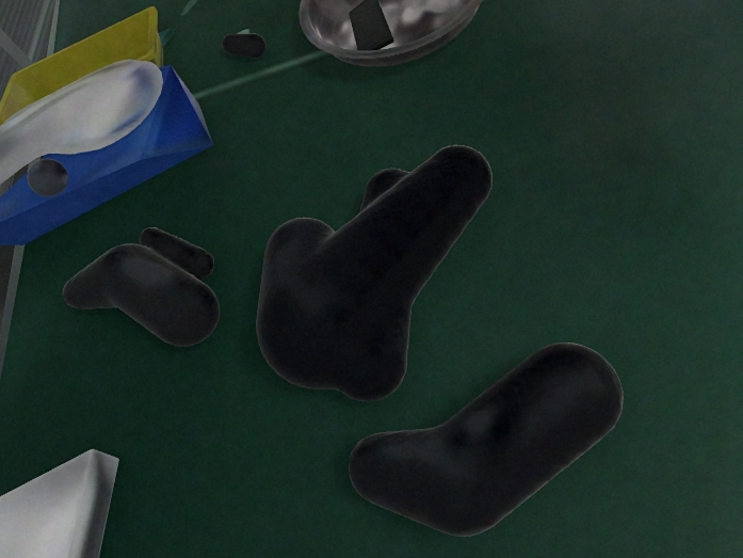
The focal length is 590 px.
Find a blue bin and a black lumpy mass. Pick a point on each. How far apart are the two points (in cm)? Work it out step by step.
Blue bin: at (178, 122), depth ≈ 55.9 cm
Black lumpy mass: at (312, 281), depth ≈ 36.5 cm
Difference across the image ≈ 19.1 cm
Depth difference = 55.9 - 36.5 = 19.4 cm
Straight-line distance = √(difference across the image² + depth difference²) = √(19.1² + 19.4²) = 27.2 cm
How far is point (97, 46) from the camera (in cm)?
67.3
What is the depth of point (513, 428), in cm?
29.4
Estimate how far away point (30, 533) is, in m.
0.376
